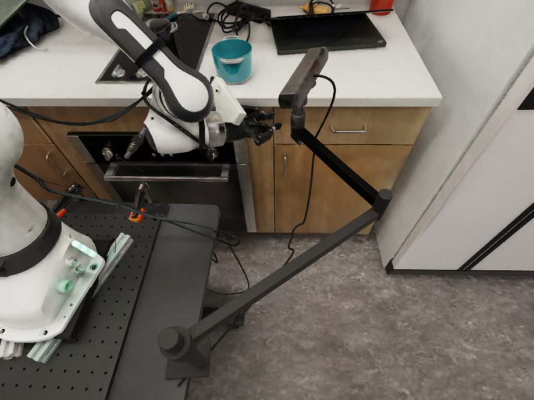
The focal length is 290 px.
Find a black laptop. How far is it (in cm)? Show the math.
Position in the image: (337, 32)
Opposite edges: (272, 36), (377, 29)
Span in the image = √((377 − 272)² + (36 − 29)²) = 105 px
Real span ≈ 35.9 cm
Depth = focal length × real span ÷ span in the image = 290 × 35.9 ÷ 105 = 99.2 cm
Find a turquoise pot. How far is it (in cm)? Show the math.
Position in the image: (236, 60)
Opposite edges: (213, 60), (252, 58)
Span in the image = √((252 − 213)² + (60 − 58)²) = 39 px
Real span ≈ 10.9 cm
Depth = focal length × real span ÷ span in the image = 290 × 10.9 ÷ 39 = 81.1 cm
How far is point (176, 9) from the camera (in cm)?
119.3
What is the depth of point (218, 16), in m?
1.018
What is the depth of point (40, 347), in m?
0.537
